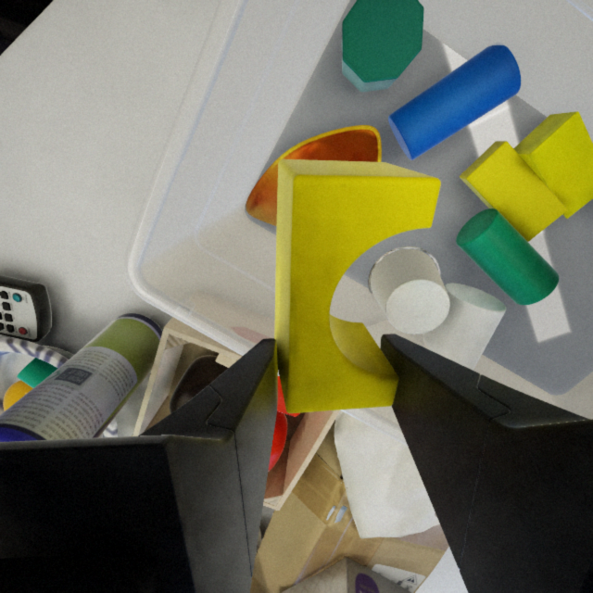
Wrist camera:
Operator: Does the flat yellow block at (528, 209) sit on the left-hand side of the gripper in this picture?
Robot: No
Operator: Work out how much the end effector should move sideways and vertically to point at the green toy block at (366, 60). Answer in meters.
Robot: Right by 0.028 m and up by 0.102 m
Operator: Is the separation between the green toy cylinder at (496, 235) and the tool tip below 0.07 m?
Robot: No
Operator: The white cylinder at (413, 280), left of the hand or right of it?
Robot: Right
